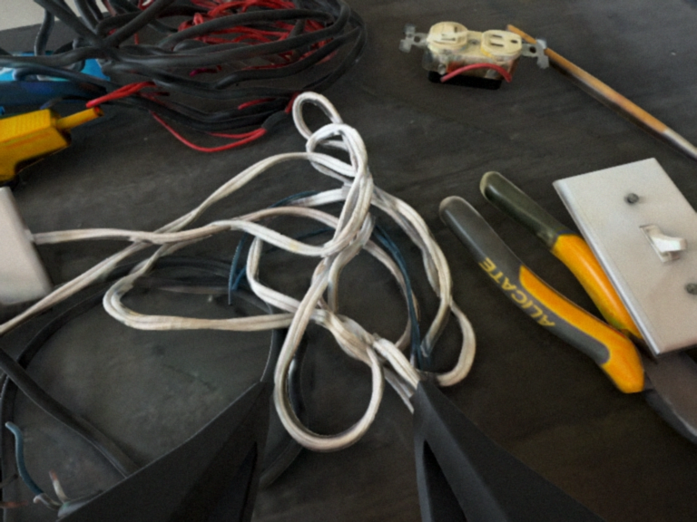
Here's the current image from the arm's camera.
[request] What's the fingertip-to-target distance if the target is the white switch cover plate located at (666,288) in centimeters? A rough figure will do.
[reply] 21 centimetres.
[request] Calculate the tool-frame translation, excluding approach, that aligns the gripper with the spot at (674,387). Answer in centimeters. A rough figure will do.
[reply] Right by 17 centimetres; down by 7 centimetres.
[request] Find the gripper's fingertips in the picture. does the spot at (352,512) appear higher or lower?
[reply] Lower.
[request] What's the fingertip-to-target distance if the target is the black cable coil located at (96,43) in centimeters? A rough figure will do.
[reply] 29 centimetres.
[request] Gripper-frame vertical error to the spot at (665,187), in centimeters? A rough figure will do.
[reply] Up by 2 centimetres.
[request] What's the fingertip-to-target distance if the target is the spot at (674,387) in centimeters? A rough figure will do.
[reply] 20 centimetres.
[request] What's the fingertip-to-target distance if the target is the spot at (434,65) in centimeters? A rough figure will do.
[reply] 28 centimetres.
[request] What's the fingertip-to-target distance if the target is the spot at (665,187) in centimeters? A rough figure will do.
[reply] 26 centimetres.
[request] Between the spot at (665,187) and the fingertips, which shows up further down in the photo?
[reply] The fingertips.
